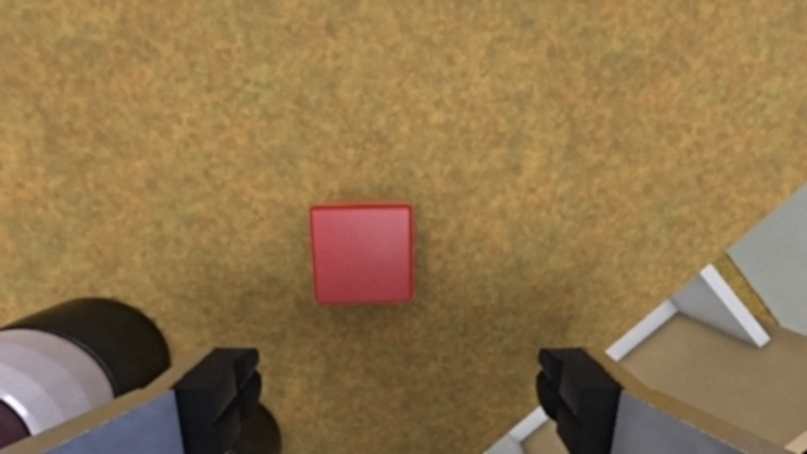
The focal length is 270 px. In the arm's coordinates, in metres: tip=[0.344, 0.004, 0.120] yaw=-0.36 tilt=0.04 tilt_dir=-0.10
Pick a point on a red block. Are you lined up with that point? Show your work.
Red block: at (378, 264)
Spot straight below the gripper: (396, 287)
Error right in the image ~ -0.007 m
Error up in the image ~ 0.023 m
Image right, in the arm's axes = (cos(yaw), sin(yaw)) = (cos(-0.36), sin(-0.36)) = (0.936, -0.352)
Image up, in the arm's axes = (-sin(yaw), cos(yaw)) = (0.352, 0.936)
Move = error right * image right + error up * image up = -0.007 * (0.936, -0.352) + 0.023 * (0.352, 0.936) = (0.002, 0.024) m
New position = tip + move = (0.344, 0.004) + (0.002, 0.024) = (0.346, 0.028) m
Length of the move = sqrt(0.002**2 + 0.024**2) = 0.024 m
Lined up (within 0.02 m)? 0.024 >= 0.02, so no
